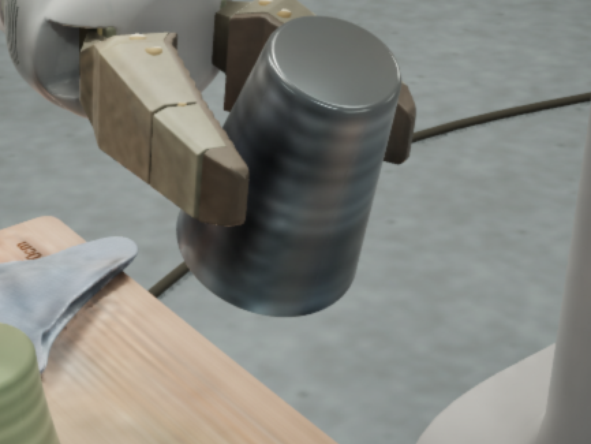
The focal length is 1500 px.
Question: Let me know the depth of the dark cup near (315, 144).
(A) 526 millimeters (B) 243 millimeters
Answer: A

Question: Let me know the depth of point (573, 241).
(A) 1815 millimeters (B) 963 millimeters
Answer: B

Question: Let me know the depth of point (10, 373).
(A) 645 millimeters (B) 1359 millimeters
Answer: A

